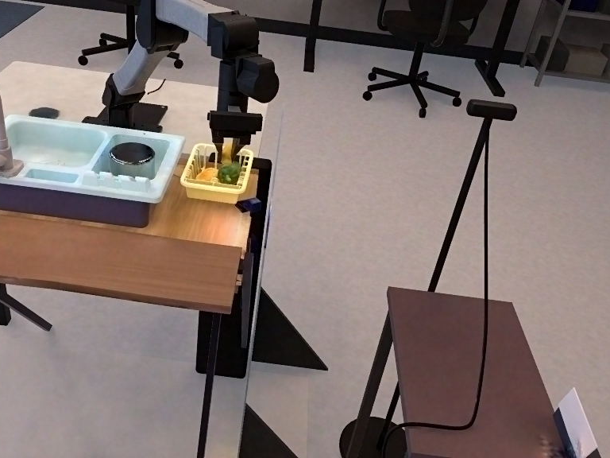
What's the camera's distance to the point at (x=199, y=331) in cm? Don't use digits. One hundred seventy-four centimetres
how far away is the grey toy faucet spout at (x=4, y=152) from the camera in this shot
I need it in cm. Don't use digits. One hundred seven centimetres
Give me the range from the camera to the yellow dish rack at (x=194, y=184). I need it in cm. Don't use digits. One hundred twenty-one centimetres
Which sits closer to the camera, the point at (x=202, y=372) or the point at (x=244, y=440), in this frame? The point at (x=244, y=440)
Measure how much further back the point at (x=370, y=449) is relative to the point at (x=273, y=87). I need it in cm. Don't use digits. Sixty-two centimetres
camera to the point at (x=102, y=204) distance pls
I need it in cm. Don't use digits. One hundred twelve centimetres
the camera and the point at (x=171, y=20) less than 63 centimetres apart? No
